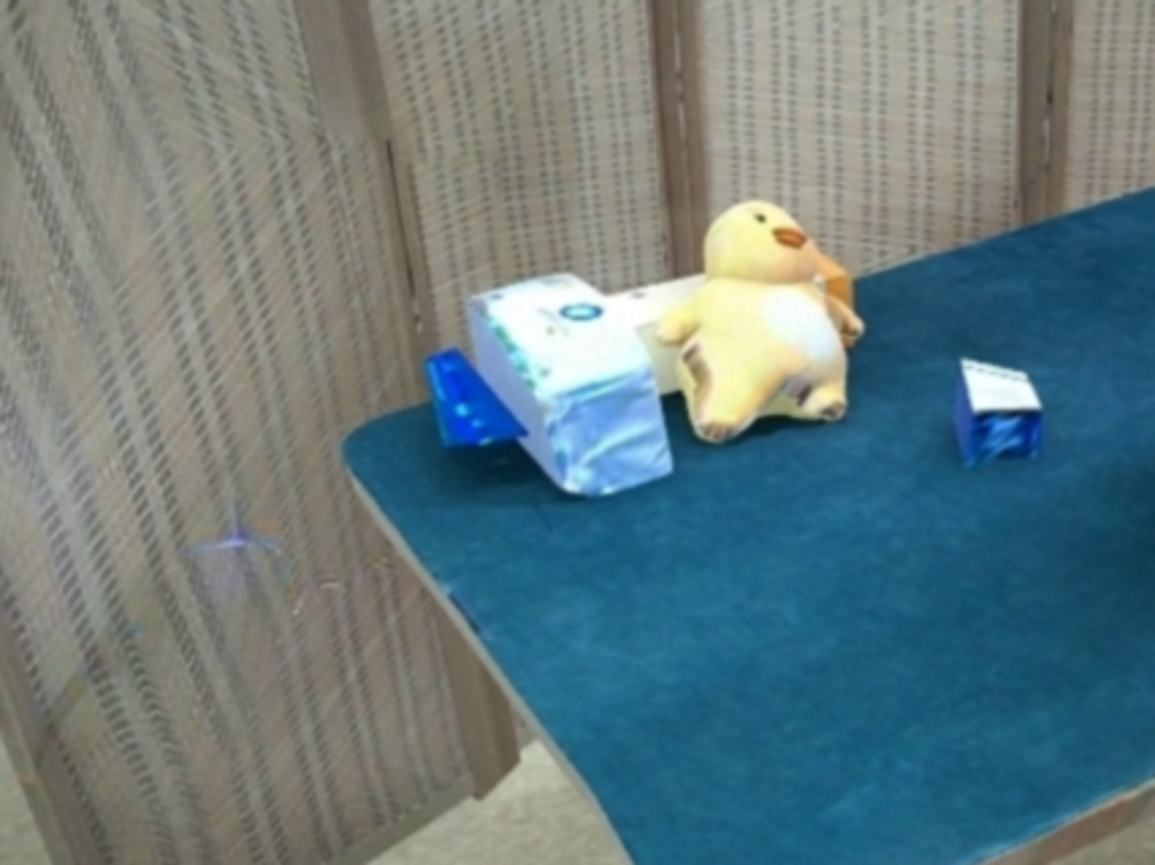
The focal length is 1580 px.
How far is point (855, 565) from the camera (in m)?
1.120
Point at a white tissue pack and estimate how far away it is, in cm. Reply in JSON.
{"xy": [538, 332], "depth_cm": 125.2}
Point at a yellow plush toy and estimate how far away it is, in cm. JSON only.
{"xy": [730, 348], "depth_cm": 126.6}
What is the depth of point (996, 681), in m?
0.995
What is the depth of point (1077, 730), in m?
0.949
